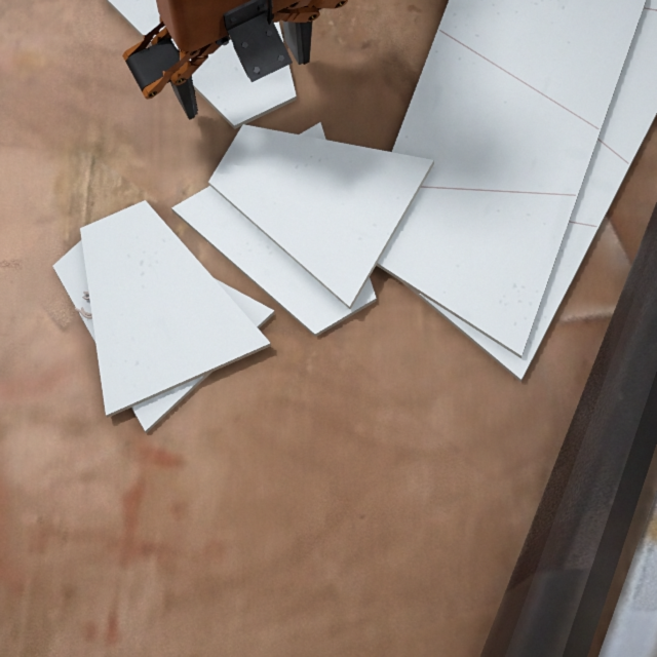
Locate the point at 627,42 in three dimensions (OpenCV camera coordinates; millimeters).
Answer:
(192, -183, 1629)

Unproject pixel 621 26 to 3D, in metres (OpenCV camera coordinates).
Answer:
(0.188, -0.194, 1.633)

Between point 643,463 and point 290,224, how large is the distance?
26.6cm

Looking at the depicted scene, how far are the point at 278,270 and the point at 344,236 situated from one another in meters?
0.047

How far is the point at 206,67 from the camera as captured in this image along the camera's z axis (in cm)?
163.6

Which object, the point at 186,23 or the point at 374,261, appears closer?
the point at 186,23

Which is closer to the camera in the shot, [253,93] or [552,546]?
[552,546]

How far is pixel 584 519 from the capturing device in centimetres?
150.6

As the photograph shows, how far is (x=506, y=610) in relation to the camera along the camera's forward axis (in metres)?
1.498

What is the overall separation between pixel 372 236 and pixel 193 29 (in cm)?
19.6

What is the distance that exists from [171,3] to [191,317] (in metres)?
0.227

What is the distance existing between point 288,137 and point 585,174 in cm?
18.9

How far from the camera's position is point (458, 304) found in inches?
61.98

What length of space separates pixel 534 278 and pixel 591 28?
0.176 meters

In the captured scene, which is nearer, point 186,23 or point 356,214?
point 186,23

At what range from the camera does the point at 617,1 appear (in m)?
1.638

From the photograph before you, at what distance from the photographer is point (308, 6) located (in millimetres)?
1527

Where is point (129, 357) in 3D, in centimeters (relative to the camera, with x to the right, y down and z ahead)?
(-12.3, 1.8, 156.9)

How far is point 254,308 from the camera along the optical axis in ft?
5.197

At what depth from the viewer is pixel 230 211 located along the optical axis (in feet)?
5.265

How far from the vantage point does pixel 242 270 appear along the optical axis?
159.2cm
